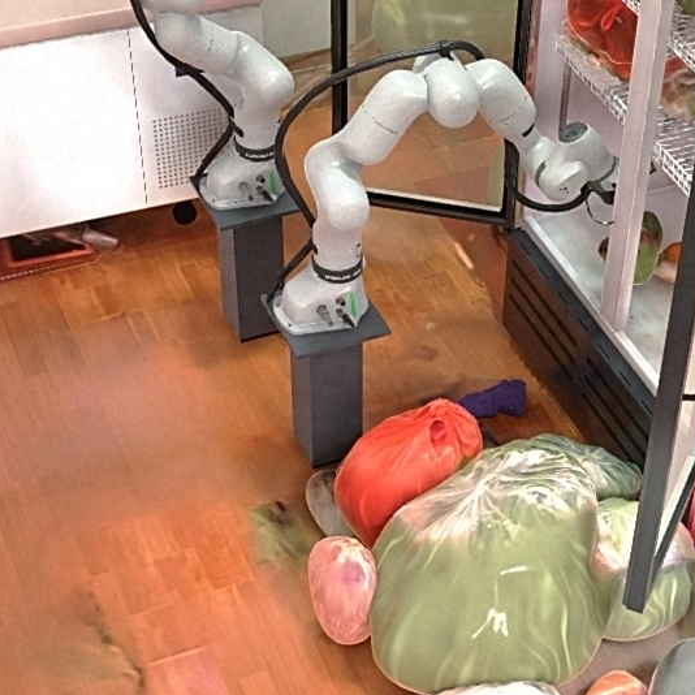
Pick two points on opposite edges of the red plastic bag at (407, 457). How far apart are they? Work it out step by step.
Real span ≈ 37.1 cm
Edges: (342, 515), (463, 408)
Apparent span = √((463 - 342)² + (515 - 408)²) = 162 px
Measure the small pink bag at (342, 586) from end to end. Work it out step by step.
Real span ≈ 25.3 cm
Edges: (342, 536), (342, 644)
Apparent span = 644 - 536 = 108 px
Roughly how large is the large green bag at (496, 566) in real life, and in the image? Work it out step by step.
Real span ≈ 53.2 cm
Edges: (376, 576), (622, 557)
Apparent span = √((622 - 376)² + (576 - 557)²) = 247 px
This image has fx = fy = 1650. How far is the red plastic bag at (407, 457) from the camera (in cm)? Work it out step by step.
Depth = focal length · real span / apparent span = 1650 · 37.1 / 162 = 377.9 cm
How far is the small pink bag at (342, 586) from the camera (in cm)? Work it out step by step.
Depth = focal length · real span / apparent span = 1650 · 25.3 / 108 = 386.5 cm
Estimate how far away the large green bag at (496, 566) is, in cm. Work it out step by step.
Depth = focal length · real span / apparent span = 1650 · 53.2 / 247 = 355.4 cm
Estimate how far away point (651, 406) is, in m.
3.841
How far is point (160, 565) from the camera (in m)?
3.916
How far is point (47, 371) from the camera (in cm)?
439.5
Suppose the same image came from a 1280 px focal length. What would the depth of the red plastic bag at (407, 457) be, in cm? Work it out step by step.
Depth = focal length · real span / apparent span = 1280 · 37.1 / 162 = 293.1 cm
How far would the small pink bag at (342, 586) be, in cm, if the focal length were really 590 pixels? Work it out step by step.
Depth = focal length · real span / apparent span = 590 · 25.3 / 108 = 138.2 cm
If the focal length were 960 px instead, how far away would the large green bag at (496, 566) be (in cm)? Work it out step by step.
Depth = focal length · real span / apparent span = 960 · 53.2 / 247 = 206.8 cm
